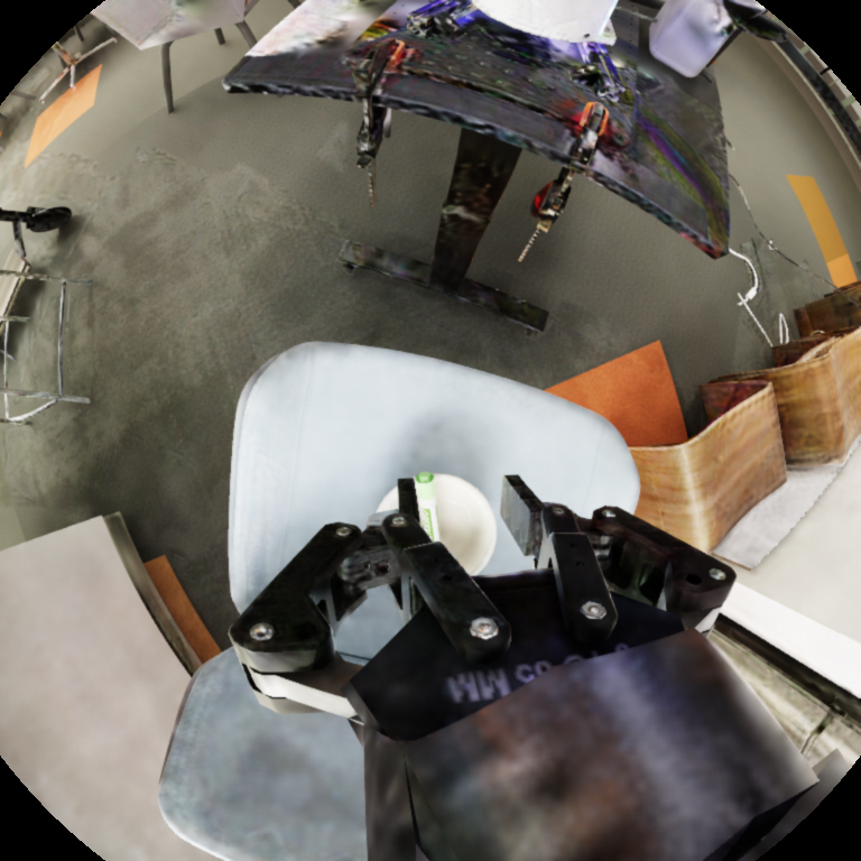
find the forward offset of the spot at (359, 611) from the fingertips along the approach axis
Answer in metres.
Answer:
Still 0.208 metres.
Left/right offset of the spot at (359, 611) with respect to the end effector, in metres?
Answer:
Roughly 0.082 metres to the left.
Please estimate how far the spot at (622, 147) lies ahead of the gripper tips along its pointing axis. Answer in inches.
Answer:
Around 5.7 inches forward.
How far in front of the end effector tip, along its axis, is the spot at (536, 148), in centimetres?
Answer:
16.1 centimetres along the approach axis.
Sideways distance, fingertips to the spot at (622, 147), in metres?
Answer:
0.194 metres to the right, approximately.
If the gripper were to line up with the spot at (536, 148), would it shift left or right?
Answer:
Right, that's it.
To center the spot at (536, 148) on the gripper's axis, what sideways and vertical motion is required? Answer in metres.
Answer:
Go 0.104 metres to the right and 0.257 metres up.
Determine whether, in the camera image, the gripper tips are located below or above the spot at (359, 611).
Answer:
In the camera image, the gripper tips are above the spot at (359, 611).
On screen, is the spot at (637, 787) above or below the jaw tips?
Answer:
In the image, the spot at (637, 787) is below the jaw tips.
